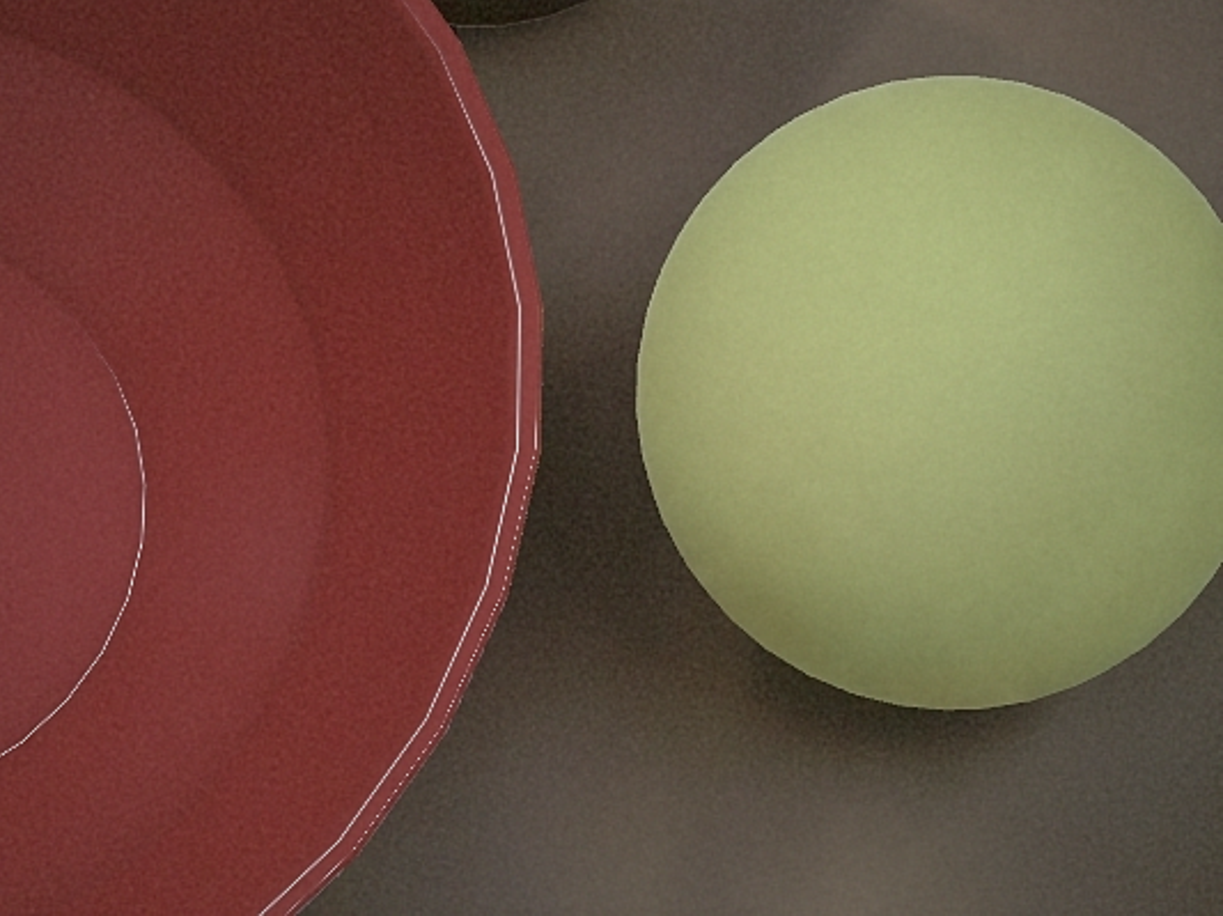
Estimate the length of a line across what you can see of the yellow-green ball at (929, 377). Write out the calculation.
Physical size ≈ 6.4 cm
Endpoints: (929, 78), (929, 708)
Size in pixels = 708 - 78 = 630 px
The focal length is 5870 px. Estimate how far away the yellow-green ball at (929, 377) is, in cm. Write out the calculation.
Distance from the camera = focal length · physical size / size in pixels = 5870 · 6.4 / 630 = 59.6 cm
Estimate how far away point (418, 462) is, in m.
0.614
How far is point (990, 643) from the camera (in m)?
0.591
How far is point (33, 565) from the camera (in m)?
0.641
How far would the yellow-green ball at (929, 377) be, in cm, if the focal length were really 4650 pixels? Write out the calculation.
Distance from the camera = focal length · physical size / size in pixels = 4650 · 6.4 / 630 = 47.2 cm
